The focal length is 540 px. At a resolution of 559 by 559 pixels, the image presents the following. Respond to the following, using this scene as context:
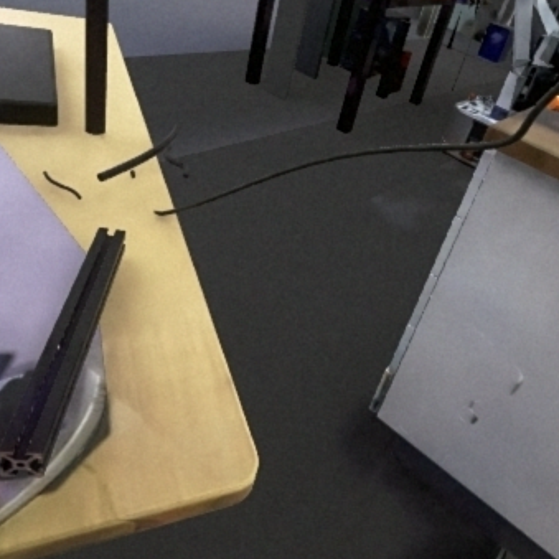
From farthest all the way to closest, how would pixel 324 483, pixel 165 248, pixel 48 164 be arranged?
pixel 324 483
pixel 48 164
pixel 165 248

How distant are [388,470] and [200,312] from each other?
1.002 metres

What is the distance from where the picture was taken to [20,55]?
32.42 inches

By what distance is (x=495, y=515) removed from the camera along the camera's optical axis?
118.8 centimetres

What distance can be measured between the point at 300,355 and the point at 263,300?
0.808 ft

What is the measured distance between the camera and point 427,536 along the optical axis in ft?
4.058

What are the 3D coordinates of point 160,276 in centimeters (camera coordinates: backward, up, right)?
(-54.3, 0.6, -11.4)

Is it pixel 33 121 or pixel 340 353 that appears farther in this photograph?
pixel 340 353

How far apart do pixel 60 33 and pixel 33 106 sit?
418mm

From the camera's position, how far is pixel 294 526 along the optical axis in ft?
3.953

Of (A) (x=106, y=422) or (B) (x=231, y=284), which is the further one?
(B) (x=231, y=284)

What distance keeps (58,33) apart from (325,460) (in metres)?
1.099

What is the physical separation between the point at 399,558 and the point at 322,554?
17.0cm

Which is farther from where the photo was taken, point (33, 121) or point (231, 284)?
point (231, 284)

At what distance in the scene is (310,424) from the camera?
141.4 centimetres

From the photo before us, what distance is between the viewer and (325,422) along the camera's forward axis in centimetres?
142.6

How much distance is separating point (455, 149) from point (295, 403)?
118.4 cm

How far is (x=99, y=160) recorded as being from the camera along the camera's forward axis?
2.270ft

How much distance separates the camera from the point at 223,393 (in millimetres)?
448

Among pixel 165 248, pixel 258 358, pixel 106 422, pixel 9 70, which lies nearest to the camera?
pixel 106 422

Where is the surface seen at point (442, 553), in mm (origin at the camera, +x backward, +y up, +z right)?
(-1214, -592, 362)

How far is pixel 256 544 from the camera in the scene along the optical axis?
1164 mm

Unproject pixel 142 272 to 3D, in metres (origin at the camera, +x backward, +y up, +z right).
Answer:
(-0.542, 0.009, -0.131)
